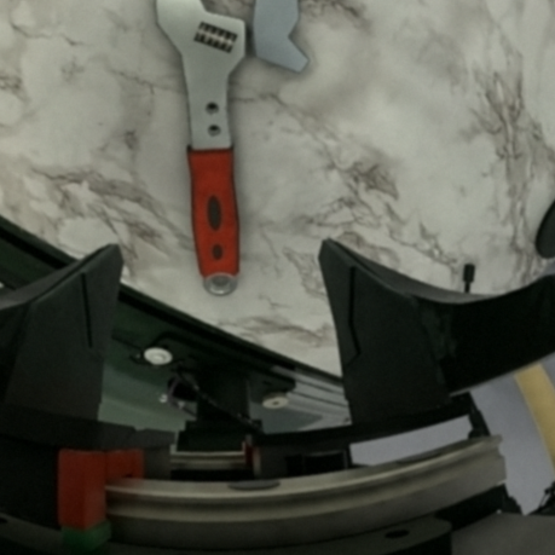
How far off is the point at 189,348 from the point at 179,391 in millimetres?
261

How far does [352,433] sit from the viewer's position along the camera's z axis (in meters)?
0.072

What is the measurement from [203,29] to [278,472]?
0.628ft

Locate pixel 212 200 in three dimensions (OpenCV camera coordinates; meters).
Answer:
(-0.043, -0.051, 0.212)

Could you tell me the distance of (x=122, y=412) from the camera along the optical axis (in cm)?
46.9

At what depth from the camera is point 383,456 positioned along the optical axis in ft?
1.606

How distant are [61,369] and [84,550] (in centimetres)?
7.5

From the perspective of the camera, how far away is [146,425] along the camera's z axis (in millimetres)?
509

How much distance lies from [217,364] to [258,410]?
0.572ft

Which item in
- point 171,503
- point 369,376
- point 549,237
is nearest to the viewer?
point 171,503

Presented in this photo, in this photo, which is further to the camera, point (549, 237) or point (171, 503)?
point (549, 237)

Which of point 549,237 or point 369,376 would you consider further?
point 549,237

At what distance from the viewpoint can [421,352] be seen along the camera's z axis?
2.70 inches

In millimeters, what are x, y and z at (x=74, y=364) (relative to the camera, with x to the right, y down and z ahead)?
(-62, 29, 88)

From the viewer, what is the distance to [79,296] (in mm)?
95

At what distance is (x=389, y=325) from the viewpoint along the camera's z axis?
0.277ft

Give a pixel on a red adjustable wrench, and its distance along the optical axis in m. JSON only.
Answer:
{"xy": [207, 58], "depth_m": 0.151}

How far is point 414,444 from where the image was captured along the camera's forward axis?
0.459 metres
